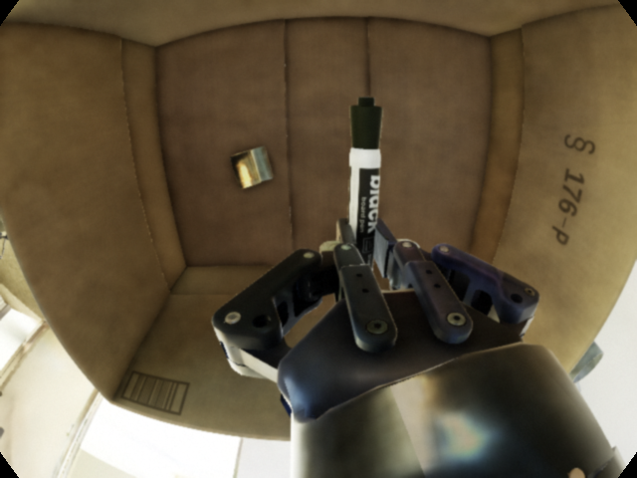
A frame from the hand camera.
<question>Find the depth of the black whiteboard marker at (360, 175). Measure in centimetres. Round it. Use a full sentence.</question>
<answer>The black whiteboard marker at (360, 175) is at a depth of 14 cm.</answer>
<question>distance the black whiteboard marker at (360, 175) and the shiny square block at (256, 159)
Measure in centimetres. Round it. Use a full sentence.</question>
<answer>The distance of the black whiteboard marker at (360, 175) from the shiny square block at (256, 159) is about 21 cm.</answer>
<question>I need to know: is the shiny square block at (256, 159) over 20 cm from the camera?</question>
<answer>yes</answer>
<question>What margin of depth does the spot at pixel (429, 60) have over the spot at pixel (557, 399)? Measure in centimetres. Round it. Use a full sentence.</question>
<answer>Relative to the camera, the spot at pixel (429, 60) is deeper than the spot at pixel (557, 399) by 23 cm.</answer>
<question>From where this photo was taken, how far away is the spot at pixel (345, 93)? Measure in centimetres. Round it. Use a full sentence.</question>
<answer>The distance from the camera to the spot at pixel (345, 93) is 28 cm.</answer>
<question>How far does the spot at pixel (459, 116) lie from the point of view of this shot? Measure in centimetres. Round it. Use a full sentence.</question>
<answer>The z-distance from the camera to the spot at pixel (459, 116) is 28 cm.</answer>
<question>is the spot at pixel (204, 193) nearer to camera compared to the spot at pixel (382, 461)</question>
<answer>no</answer>
